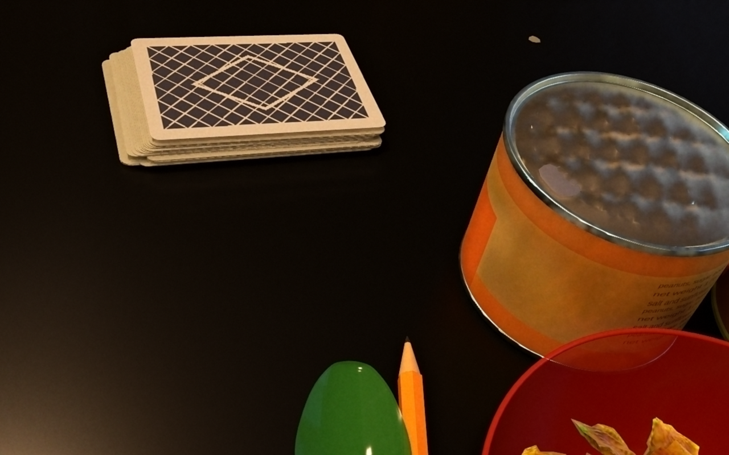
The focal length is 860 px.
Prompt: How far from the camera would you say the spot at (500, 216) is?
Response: 27.1 cm

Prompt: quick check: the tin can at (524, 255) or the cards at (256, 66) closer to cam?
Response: the tin can

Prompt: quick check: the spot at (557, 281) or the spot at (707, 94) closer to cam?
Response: the spot at (557, 281)

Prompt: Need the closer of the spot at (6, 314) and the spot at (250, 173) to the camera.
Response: the spot at (6, 314)

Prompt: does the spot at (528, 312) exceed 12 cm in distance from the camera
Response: yes

